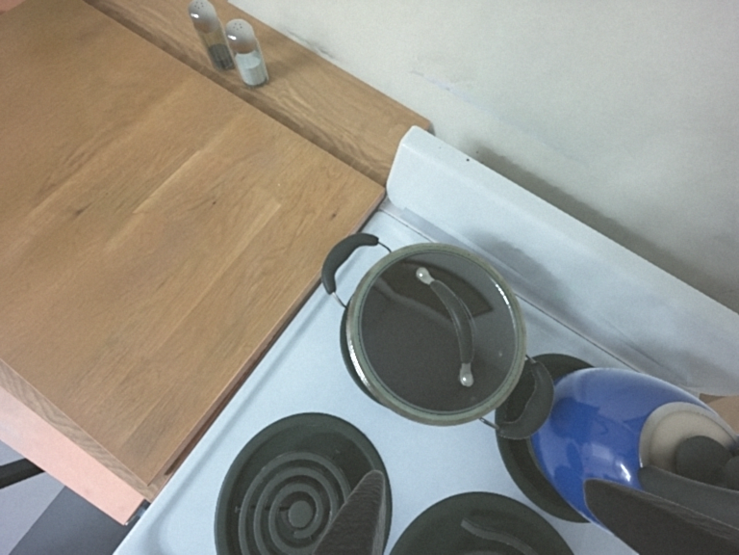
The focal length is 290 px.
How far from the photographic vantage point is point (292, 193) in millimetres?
409

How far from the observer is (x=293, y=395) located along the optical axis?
0.358 m

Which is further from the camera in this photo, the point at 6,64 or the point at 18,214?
the point at 6,64

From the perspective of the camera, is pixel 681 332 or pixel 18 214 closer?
pixel 681 332

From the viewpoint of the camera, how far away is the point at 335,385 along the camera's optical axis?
366mm

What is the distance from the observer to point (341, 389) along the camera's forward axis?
1.197 feet

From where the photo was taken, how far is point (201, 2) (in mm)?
411

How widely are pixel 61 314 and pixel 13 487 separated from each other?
4.491ft

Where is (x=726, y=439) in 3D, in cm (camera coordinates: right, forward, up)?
(29.9, 24.1, -13.5)

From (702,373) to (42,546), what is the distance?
1562 mm

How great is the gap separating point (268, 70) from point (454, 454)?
25.53 inches

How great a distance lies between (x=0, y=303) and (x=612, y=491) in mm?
578

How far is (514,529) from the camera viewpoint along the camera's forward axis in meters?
0.341

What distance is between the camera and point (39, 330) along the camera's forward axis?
0.337 metres

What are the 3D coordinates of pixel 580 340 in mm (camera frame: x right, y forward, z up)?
(295, 403, -88)

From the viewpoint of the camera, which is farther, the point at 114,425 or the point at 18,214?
the point at 18,214

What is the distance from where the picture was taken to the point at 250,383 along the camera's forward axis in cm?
35.1
